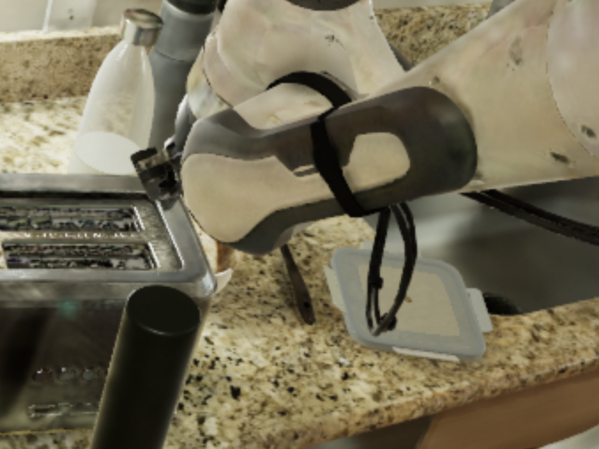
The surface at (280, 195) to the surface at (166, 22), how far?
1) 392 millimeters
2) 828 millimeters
2)

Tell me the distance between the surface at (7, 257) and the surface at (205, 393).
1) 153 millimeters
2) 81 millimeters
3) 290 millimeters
3)

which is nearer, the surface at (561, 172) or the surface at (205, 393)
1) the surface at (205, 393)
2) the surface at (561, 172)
2)

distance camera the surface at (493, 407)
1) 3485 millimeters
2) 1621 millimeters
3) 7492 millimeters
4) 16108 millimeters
2)

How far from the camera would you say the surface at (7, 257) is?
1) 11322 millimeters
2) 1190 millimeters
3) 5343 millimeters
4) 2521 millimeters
2)

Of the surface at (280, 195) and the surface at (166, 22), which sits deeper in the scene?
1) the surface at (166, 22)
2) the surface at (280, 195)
1)

